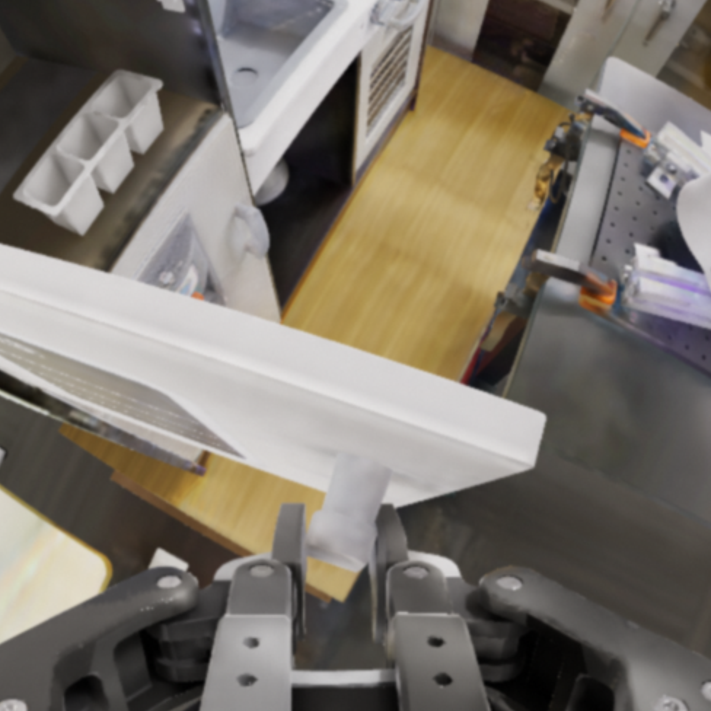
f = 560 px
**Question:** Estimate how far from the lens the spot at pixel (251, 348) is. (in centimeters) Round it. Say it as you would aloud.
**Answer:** nine centimetres

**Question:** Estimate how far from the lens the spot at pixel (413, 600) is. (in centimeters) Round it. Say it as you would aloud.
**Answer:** nine centimetres

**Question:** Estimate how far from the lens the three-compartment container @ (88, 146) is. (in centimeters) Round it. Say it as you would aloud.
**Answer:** forty centimetres

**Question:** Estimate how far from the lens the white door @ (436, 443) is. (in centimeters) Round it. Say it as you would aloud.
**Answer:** nine centimetres

